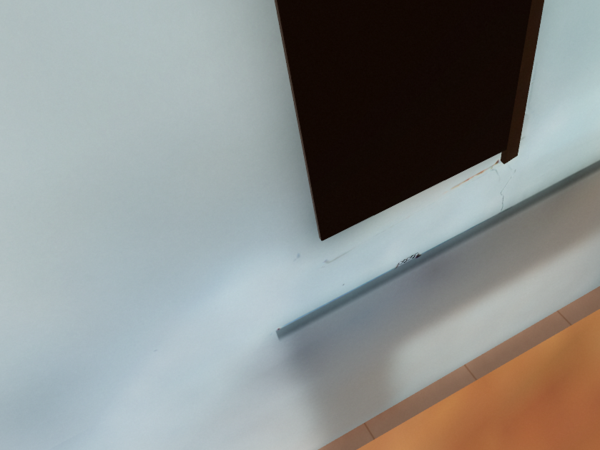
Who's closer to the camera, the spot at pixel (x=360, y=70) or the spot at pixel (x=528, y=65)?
the spot at pixel (x=360, y=70)
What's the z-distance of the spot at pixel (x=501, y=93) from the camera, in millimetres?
1231 mm
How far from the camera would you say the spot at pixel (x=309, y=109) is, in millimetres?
1026 mm
